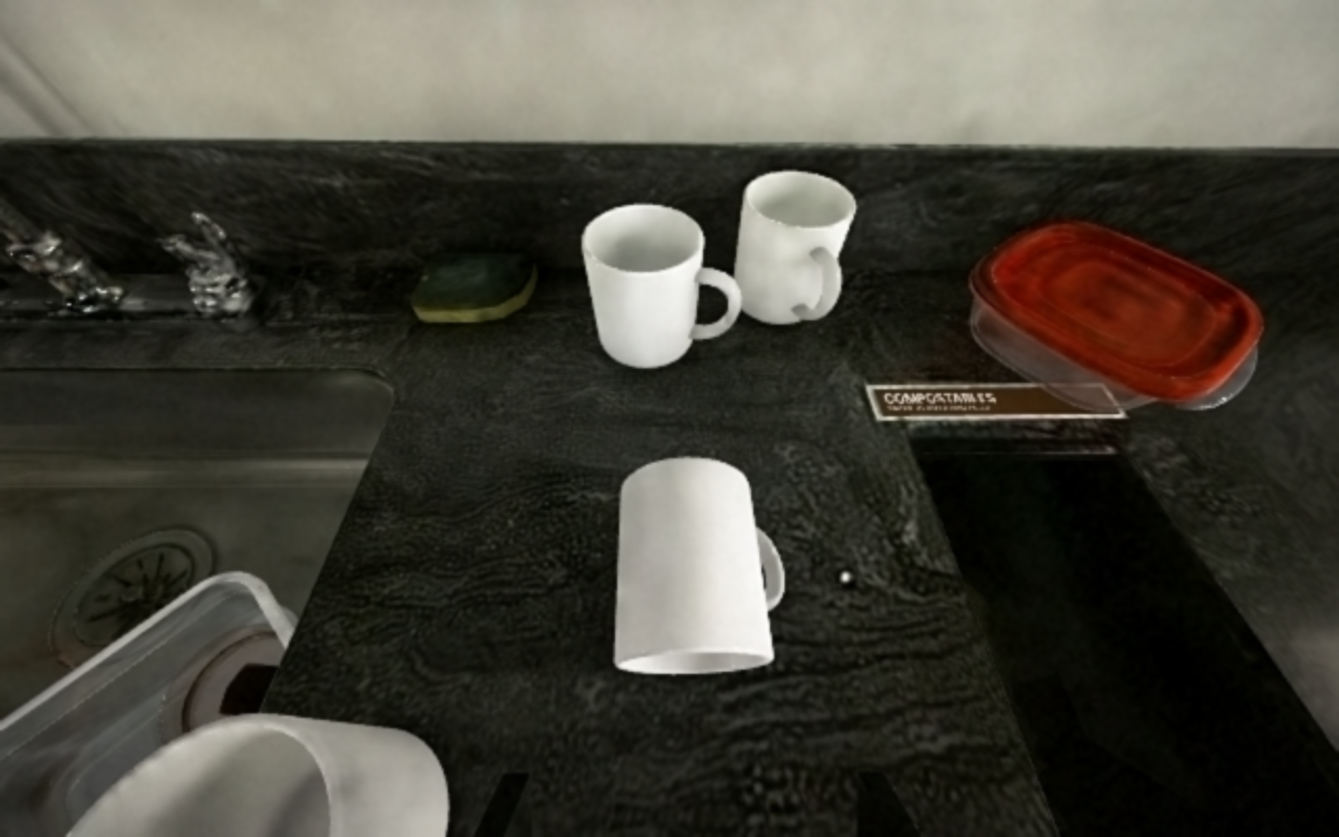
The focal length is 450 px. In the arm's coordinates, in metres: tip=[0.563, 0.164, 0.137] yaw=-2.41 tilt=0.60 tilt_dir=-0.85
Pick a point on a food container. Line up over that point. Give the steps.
Food container: at (1047, 363)
Spot straight below the gripper: (681, 762)
Offset right in the image: about 0.254 m
Offset up in the image: about 0.221 m
Image right, in the arm's axes = (cos(yaw), sin(yaw)) = (cos(-2.41), sin(-2.41)) = (-0.744, -0.668)
Image up, in the arm's axes = (-sin(yaw), cos(yaw)) = (0.668, -0.744)
Move = offset right * image right + offset up * image up = 0.254 * (-0.744, -0.668) + 0.221 * (0.668, -0.744) = (-0.041, -0.334) m
New position = tip + move = (0.563, 0.164) + (-0.041, -0.334) = (0.522, -0.170) m
Length of the move = sqrt((-0.041)^2 + (-0.334)^2) = 0.337 m
Lined up already (within 0.02 m)? 0.337 >= 0.02, so no
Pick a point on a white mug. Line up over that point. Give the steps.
White mug: at (664, 532)
Spot straight below the gripper: (681, 762)
Offset right in the image: about -0.009 m
Offset up in the image: about 0.082 m
Image right, in the arm's axes = (cos(yaw), sin(yaw)) = (cos(-2.41), sin(-2.41)) = (-0.744, -0.668)
Image up, in the arm's axes = (-sin(yaw), cos(yaw)) = (0.668, -0.744)
Move = offset right * image right + offset up * image up = -0.009 * (-0.744, -0.668) + 0.082 * (0.668, -0.744) = (0.061, -0.055) m
New position = tip + move = (0.563, 0.164) + (0.061, -0.055) = (0.624, 0.109) m
Length of the move = sqrt(0.061^2 + (-0.055)^2) = 0.082 m
Lined up already (within 0.02 m)? 0.082 >= 0.02, so no
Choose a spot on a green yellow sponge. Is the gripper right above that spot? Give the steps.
Green yellow sponge: at (450, 287)
Spot straight below the gripper: (681, 762)
Offset right in the image: about -0.184 m
Offset up in the image: about 0.307 m
Image right, in the arm's axes = (cos(yaw), sin(yaw)) = (cos(-2.41), sin(-2.41)) = (-0.744, -0.668)
Image up, in the arm's axes = (-sin(yaw), cos(yaw)) = (0.668, -0.744)
Move = offset right * image right + offset up * image up = -0.184 * (-0.744, -0.668) + 0.307 * (0.668, -0.744) = (0.342, -0.105) m
New position = tip + move = (0.563, 0.164) + (0.342, -0.105) = (0.905, 0.059) m
Length of the move = sqrt(0.342^2 + (-0.105)^2) = 0.358 m
Lined up (within 0.02 m)? 0.358 >= 0.02, so no
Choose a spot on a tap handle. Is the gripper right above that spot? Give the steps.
Tap handle: at (227, 260)
Spot straight below the gripper: (681, 762)
Offset right in the image: about -0.296 m
Offset up in the image: about 0.262 m
Image right, in the arm's axes = (cos(yaw), sin(yaw)) = (cos(-2.41), sin(-2.41)) = (-0.744, -0.668)
Image up, in the arm's axes = (-sin(yaw), cos(yaw)) = (0.668, -0.744)
Move = offset right * image right + offset up * image up = -0.296 * (-0.744, -0.668) + 0.262 * (0.668, -0.744) = (0.395, 0.003) m
New position = tip + move = (0.563, 0.164) + (0.395, 0.003) = (0.958, 0.167) m
Length of the move = sqrt(0.395^2 + 0.003^2) = 0.395 m
Lined up (within 0.02 m)? 0.395 >= 0.02, so no
